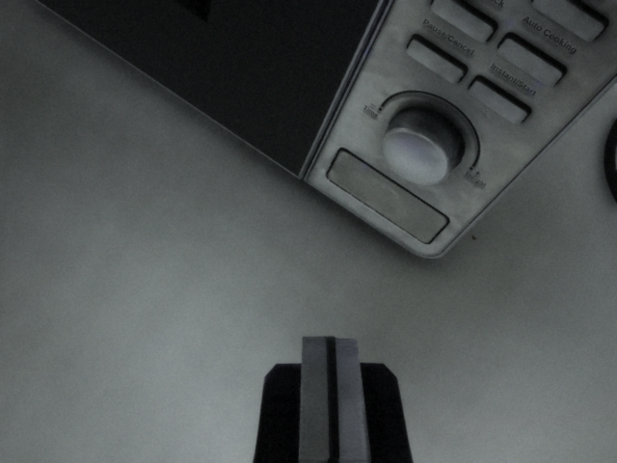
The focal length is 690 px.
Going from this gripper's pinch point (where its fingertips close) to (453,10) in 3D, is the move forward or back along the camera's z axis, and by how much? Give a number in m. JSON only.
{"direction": "forward", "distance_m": 0.089}

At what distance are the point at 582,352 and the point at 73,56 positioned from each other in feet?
1.008

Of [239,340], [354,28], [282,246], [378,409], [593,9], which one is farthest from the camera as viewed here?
[282,246]

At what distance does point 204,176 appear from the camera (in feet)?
1.136

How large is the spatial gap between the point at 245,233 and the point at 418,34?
0.446 ft

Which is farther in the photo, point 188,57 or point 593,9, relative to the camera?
point 188,57

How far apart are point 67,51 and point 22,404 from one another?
18.4 cm

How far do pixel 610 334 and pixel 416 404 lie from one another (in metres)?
0.123

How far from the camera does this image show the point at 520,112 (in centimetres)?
24.5

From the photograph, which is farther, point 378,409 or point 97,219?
point 97,219

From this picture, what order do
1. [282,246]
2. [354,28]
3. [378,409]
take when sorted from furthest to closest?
[282,246] → [354,28] → [378,409]

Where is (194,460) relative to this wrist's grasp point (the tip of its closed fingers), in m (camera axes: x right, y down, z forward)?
(-0.051, 0.065, 0.143)

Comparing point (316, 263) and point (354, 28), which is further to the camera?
point (316, 263)

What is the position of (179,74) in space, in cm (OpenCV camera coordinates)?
(-6.3, -7.7, 33.5)

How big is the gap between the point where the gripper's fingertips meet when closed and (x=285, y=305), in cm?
18.6

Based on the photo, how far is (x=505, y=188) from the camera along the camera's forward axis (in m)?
0.279

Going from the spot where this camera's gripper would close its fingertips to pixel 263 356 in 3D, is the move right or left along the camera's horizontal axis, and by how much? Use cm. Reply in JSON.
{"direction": "left", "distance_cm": 2.4}

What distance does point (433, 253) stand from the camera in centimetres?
33.5

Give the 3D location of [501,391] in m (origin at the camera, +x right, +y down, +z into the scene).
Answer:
(0.094, 0.078, 0.334)

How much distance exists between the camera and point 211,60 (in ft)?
1.032

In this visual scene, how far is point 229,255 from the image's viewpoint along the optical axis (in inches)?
12.98

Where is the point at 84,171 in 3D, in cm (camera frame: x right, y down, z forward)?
(-10.8, -2.9, 33.0)

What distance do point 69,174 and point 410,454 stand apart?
262 millimetres

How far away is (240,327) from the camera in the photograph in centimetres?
31.4

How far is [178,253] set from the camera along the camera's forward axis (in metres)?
0.323

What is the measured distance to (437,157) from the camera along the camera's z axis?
0.268 metres

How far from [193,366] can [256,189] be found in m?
0.098
